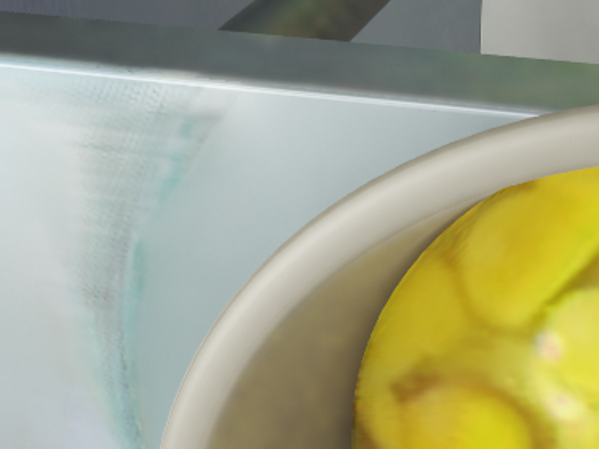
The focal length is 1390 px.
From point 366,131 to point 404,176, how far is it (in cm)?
9.6

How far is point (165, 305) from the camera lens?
0.393 m

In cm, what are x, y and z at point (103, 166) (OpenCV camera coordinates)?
(-5.3, -1.6, 38.0)

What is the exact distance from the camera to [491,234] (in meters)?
0.323

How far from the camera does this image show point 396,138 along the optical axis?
1.138 feet

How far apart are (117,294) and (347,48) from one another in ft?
0.315

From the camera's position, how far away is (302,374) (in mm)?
320

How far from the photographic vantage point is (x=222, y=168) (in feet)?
1.205

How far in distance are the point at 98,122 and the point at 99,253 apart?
0.040 meters

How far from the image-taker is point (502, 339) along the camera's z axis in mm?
337

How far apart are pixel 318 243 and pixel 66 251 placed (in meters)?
0.148

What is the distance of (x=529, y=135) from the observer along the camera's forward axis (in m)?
0.242

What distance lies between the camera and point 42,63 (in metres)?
0.373

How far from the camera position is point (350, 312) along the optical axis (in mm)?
319

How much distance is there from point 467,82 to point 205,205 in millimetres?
78

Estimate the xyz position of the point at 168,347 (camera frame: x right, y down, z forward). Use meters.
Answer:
(-0.038, 0.035, 0.399)

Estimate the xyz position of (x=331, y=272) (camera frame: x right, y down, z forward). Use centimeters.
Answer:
(0.6, 0.9, 26.8)
